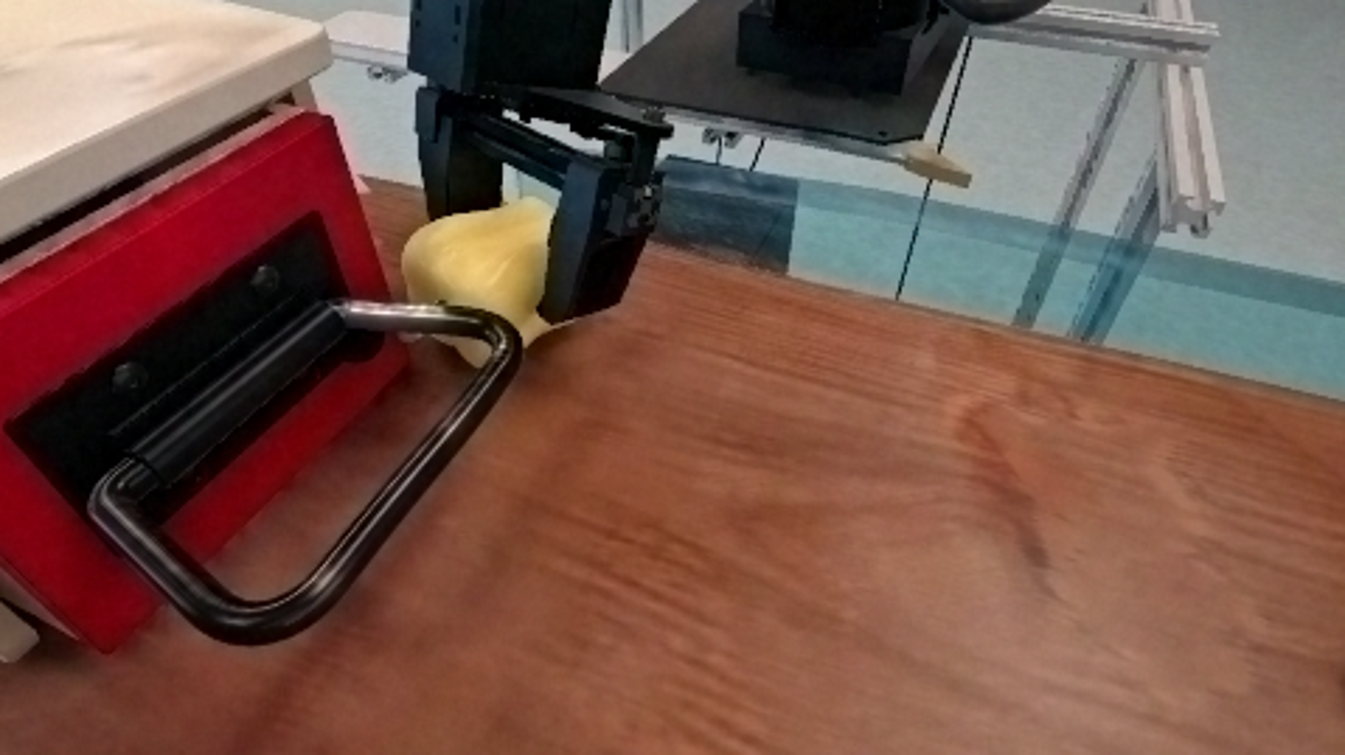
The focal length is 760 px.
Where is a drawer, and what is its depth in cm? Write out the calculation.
Pixel: (175, 413)
Edges: (68, 227), (285, 639)
Apparent size = sqrt((285 - 68)^2 + (639 - 227)^2) = 466 px
True size: about 9.6 cm
Distance from the camera = focal length * true size / apparent size = 760 * 9.6 / 466 = 15.7 cm
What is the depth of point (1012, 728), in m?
0.168
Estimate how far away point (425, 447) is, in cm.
17.2
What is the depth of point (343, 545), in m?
0.153
